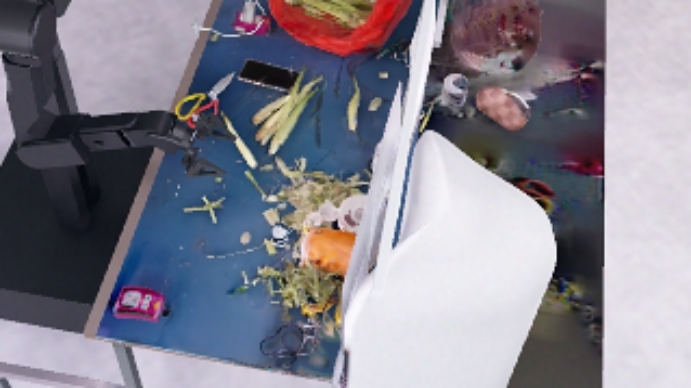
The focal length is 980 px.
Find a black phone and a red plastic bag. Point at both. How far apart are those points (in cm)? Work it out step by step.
Black phone: pixel (287, 79), depth ≈ 267.3 cm
Red plastic bag: pixel (375, 27), depth ≈ 269.8 cm
Difference in the image plane ≈ 28.3 cm
Depth difference = 269.8 - 267.3 = 2.5 cm
Distance = sqrt(difference in the image plane^2 + depth difference^2) = sqrt(28.3^2 + 2.5^2) = 28.4 cm
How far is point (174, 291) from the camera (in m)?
2.249
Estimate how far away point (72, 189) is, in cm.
280.4
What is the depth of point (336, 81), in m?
2.697
